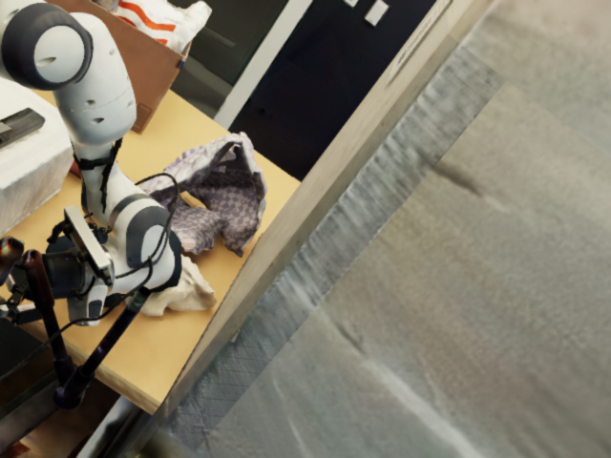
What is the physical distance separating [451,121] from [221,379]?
0.597 metres

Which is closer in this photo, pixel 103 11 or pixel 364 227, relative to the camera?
pixel 364 227

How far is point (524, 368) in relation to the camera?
1129mm

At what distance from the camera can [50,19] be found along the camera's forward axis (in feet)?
2.689

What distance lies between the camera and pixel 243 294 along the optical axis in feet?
4.112

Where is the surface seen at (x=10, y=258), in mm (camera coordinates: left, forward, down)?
(353, 848, 35)

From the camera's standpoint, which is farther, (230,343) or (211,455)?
(211,455)

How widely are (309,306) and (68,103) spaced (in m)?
0.483

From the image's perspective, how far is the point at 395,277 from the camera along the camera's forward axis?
1.105 metres

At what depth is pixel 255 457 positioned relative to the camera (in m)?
1.299

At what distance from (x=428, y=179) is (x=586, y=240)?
0.809ft

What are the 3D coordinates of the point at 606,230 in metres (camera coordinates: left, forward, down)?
(-0.434, 1.018, 0.002)

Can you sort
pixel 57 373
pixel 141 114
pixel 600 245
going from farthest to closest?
1. pixel 141 114
2. pixel 600 245
3. pixel 57 373

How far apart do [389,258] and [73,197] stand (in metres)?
0.829

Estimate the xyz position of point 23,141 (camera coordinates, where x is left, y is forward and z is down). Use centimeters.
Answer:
(54.3, 136.3, -16.8)

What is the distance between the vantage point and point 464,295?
1097 millimetres

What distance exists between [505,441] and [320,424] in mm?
315

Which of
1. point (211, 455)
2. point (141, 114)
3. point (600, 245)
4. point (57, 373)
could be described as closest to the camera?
point (57, 373)

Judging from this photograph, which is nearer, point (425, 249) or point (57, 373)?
point (57, 373)

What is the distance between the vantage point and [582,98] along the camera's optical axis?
0.952 meters

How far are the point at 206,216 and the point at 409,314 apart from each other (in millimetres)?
739

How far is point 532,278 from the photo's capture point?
1.066 metres

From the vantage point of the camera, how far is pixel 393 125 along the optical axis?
3.330 feet
